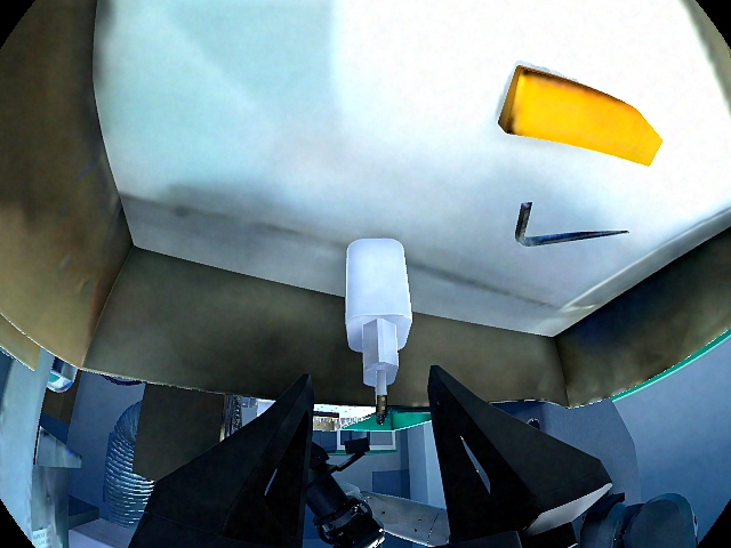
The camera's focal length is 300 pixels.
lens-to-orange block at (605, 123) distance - 6.9 centimeters
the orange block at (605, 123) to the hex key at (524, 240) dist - 7.3 centimeters
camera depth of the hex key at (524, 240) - 13.2 centimeters
